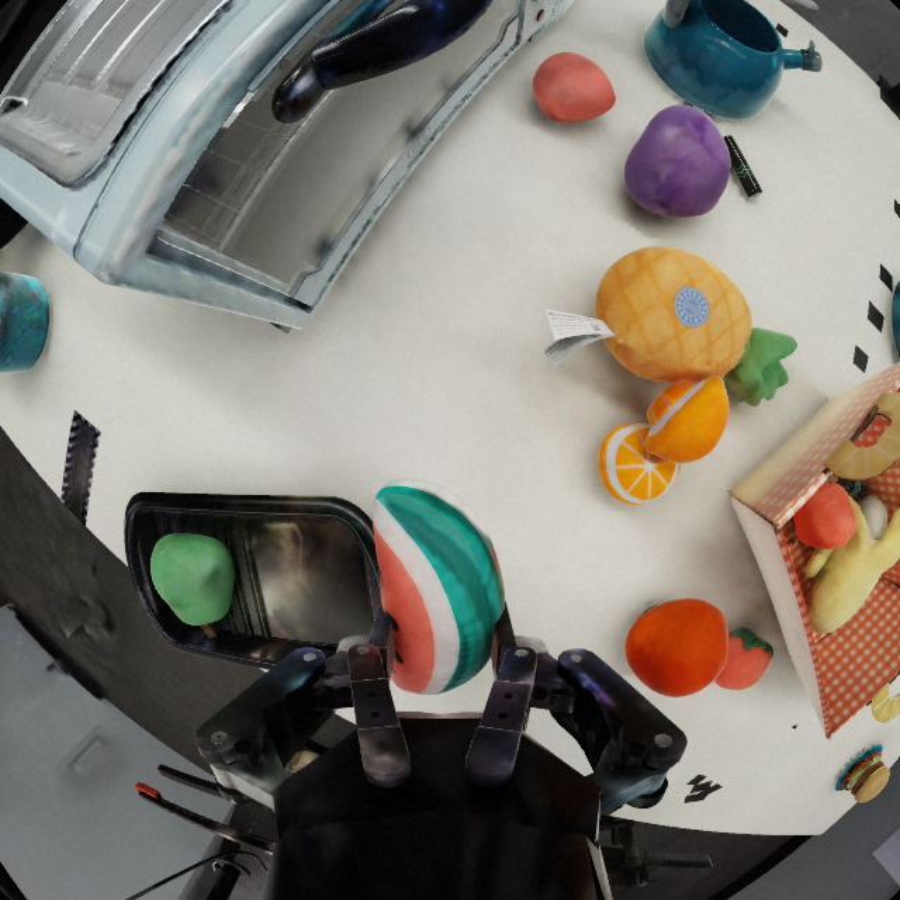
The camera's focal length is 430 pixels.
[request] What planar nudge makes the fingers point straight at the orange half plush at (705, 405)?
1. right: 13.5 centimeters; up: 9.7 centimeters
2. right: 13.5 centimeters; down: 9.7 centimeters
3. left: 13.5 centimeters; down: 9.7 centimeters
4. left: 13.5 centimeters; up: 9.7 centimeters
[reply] 1
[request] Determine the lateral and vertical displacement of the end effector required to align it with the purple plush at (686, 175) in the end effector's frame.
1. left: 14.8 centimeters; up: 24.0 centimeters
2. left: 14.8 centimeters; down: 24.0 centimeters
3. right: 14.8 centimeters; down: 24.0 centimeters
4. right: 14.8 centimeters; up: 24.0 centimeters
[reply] 4
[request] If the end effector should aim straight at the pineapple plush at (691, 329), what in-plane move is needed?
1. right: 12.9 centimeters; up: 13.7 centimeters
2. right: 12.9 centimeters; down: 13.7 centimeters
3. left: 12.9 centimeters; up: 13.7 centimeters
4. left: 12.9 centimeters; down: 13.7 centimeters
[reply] 1
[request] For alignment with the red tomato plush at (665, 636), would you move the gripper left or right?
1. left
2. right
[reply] 2
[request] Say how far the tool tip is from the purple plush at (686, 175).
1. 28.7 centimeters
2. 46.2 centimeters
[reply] 1
